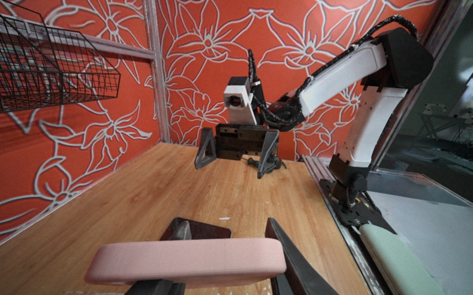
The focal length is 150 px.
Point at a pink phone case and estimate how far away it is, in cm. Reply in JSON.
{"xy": [203, 269], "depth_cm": 5.0}
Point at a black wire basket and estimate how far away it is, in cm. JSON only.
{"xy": [26, 24], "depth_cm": 28.1}
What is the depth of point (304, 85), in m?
0.312
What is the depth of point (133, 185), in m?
0.476
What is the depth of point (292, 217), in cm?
41.8
